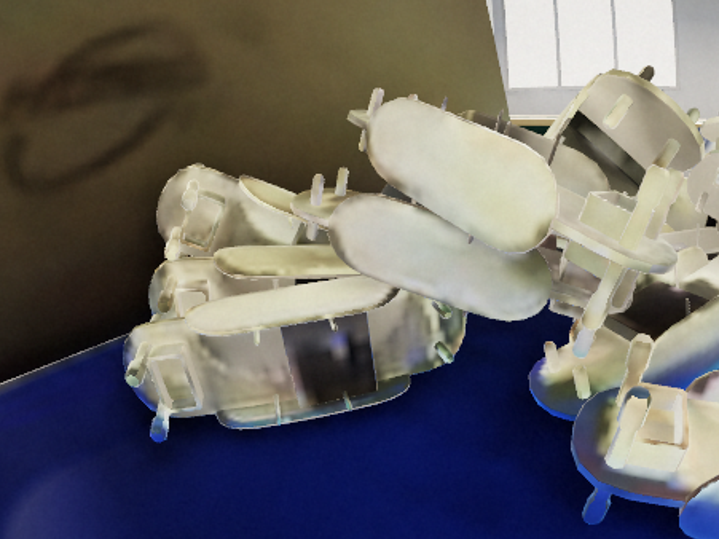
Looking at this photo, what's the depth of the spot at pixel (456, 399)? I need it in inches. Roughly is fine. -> 4 inches
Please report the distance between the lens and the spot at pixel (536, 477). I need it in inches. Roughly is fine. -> 3 inches
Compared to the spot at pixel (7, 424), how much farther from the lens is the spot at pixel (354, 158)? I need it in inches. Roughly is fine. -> 4 inches
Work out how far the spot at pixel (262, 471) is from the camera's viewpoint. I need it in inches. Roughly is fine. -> 4 inches
